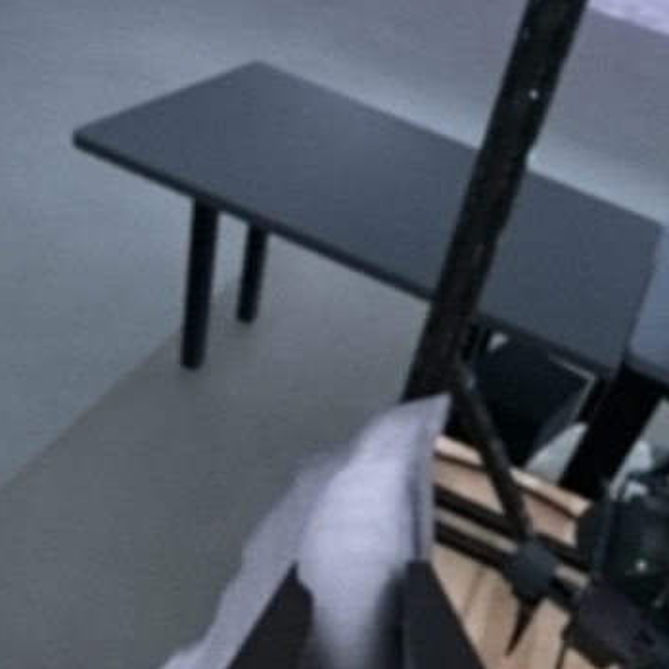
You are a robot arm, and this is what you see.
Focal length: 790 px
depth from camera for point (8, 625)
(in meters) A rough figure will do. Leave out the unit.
1.5
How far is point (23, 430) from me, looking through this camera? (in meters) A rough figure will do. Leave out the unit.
1.9
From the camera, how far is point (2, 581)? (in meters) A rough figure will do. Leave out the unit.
1.6
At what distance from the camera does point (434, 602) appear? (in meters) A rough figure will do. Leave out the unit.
0.1
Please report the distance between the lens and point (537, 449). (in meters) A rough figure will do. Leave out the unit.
2.0
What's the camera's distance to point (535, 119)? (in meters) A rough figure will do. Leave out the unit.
0.6
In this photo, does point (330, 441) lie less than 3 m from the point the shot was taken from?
yes
